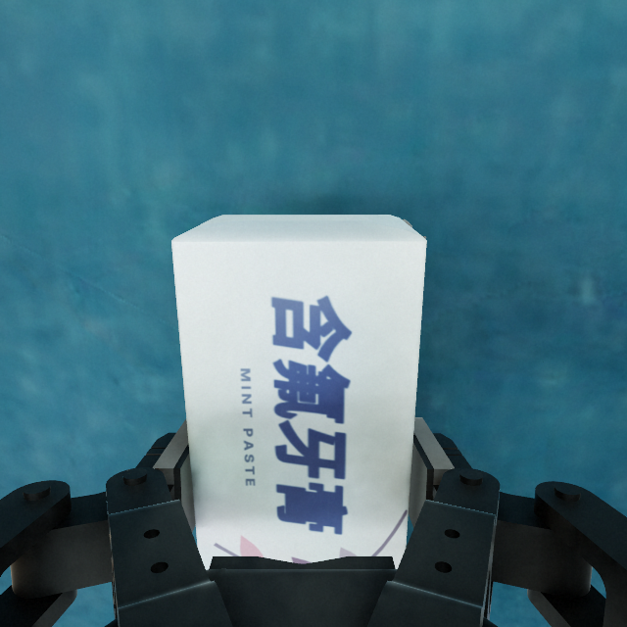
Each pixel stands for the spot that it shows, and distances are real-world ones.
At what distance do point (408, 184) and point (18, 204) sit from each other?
0.151 meters

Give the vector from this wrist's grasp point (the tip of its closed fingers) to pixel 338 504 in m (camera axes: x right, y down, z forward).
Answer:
(0.009, 0.007, -0.025)

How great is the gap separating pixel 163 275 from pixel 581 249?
170mm

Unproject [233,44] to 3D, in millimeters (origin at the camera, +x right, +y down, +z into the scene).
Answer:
(-28, -95, 174)

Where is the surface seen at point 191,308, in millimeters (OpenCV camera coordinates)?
(-27, -1, 110)

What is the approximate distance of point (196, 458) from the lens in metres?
0.122

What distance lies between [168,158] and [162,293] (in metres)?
0.054

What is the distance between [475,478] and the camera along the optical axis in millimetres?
106

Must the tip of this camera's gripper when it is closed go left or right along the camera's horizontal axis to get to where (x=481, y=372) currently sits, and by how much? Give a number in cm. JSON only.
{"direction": "right", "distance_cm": 7.6}

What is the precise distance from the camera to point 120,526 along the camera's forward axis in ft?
0.267

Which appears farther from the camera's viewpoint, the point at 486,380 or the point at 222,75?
the point at 486,380

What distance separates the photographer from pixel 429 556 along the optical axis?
74 mm

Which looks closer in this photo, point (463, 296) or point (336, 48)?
point (336, 48)

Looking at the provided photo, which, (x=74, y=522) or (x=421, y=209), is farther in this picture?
(x=421, y=209)

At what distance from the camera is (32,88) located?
0.585 ft

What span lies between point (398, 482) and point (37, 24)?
191mm

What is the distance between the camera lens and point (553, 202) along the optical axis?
0.193m

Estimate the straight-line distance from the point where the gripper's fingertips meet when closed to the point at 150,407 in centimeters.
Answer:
9.9

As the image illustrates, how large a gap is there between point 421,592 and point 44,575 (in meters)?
0.078

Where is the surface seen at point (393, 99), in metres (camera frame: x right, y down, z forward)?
(0.029, -0.078, 0.181)

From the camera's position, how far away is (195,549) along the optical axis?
0.076 metres

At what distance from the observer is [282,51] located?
175 millimetres

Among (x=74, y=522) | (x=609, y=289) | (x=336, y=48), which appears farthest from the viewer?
(x=609, y=289)

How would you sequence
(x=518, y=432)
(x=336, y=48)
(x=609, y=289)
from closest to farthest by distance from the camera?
(x=336, y=48), (x=609, y=289), (x=518, y=432)

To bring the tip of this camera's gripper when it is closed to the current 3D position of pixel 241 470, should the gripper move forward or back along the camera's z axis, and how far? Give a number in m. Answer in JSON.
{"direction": "back", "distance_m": 0.028}

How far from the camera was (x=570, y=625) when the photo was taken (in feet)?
0.305

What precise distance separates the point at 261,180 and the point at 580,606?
16.0 cm
